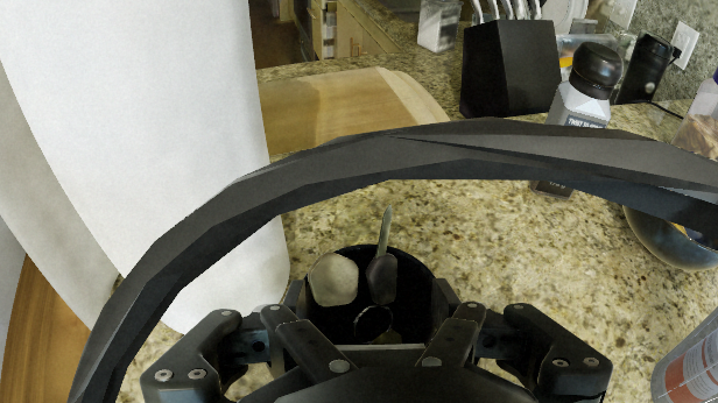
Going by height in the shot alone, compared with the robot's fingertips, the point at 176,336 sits lower.
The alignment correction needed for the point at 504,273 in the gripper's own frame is 13.2 cm right and 3.4 cm down.
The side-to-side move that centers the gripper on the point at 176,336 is 15.4 cm left.
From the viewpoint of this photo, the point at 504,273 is 32.9 cm away.
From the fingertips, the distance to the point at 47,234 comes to 23.3 cm.
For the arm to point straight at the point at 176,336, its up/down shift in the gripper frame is 7.4 cm down.
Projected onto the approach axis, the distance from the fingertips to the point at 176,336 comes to 7.8 cm.
